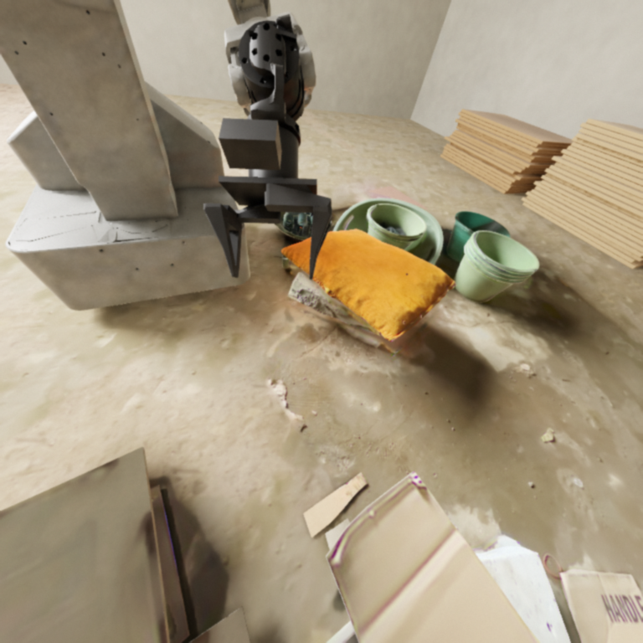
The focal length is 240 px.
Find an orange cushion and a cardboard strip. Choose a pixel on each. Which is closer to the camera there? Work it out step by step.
Orange cushion: at (381, 285), depth ≈ 60.6 cm
Cardboard strip: at (342, 494), depth ≈ 51.6 cm
Comparison: 51.6 < 60.6
Closer to the camera: cardboard strip
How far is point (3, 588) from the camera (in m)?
0.11
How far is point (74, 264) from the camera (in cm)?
54.8
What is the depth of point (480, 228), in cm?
118.6
